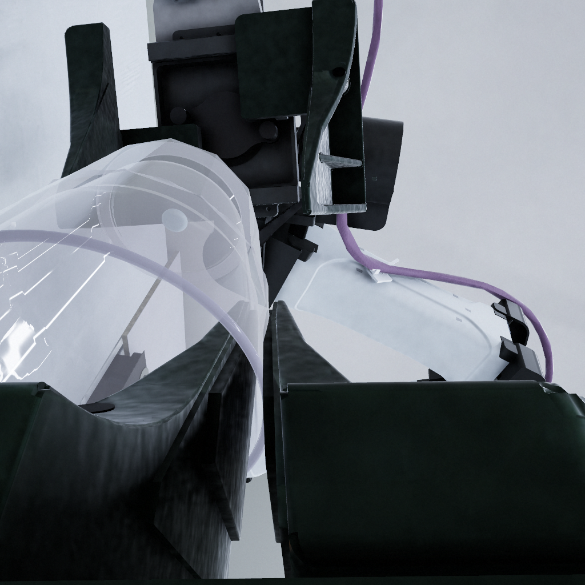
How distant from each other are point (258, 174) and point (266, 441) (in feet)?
0.77

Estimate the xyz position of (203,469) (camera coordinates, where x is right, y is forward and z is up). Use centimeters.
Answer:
(-1.4, 8.6, -2.8)

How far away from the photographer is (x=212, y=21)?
0.29 metres

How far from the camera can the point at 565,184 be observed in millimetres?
752

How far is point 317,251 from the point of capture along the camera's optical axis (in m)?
0.40

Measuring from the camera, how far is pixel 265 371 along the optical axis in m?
0.10

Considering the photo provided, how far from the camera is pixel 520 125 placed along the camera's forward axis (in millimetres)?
700

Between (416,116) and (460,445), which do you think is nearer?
(460,445)

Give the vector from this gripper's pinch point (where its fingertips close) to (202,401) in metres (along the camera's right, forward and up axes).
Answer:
(-0.005, -0.060, -0.016)

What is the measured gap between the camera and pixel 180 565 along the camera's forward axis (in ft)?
0.25

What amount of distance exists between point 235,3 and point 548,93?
0.52 meters

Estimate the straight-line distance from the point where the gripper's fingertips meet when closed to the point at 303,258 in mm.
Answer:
253

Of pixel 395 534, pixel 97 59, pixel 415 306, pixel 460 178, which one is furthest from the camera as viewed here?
pixel 460 178

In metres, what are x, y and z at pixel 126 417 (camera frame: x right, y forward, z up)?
(-0.020, 0.068, -0.015)

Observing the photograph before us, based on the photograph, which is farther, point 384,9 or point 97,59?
point 384,9

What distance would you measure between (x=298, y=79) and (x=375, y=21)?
109 mm

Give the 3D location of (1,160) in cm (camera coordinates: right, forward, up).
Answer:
(-19.6, 37.3, 8.8)

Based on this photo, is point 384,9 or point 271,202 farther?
point 384,9

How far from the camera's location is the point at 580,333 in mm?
917

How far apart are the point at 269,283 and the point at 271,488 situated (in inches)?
12.36

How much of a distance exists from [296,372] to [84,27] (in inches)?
10.01

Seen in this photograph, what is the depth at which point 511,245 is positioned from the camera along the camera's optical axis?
80.8 cm

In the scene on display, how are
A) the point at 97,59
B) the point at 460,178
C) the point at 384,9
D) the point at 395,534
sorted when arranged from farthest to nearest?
1. the point at 460,178
2. the point at 384,9
3. the point at 97,59
4. the point at 395,534

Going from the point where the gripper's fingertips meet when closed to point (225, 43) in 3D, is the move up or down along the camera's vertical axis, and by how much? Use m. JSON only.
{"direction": "up", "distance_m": 0.129}

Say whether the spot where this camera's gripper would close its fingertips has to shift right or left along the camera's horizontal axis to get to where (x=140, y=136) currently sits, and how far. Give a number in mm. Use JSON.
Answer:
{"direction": "left", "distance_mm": 71}

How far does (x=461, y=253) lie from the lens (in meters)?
0.81

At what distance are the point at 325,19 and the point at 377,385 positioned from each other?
0.859ft
